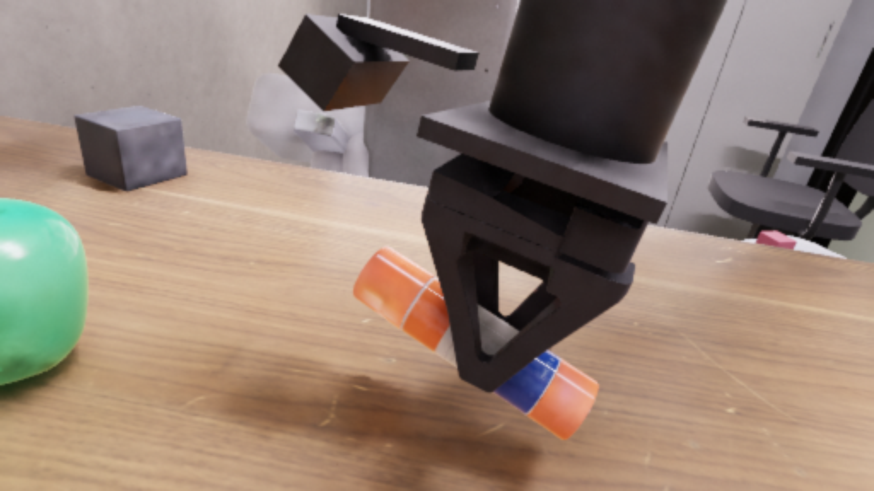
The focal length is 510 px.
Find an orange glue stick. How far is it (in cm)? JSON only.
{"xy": [555, 406], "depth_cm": 19.3}
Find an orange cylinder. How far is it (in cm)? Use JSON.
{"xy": [391, 294], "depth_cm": 20.6}
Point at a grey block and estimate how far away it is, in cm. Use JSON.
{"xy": [108, 140], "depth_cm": 38.5}
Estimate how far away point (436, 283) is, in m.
0.21
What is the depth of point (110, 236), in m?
0.34
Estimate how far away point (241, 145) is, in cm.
175.0
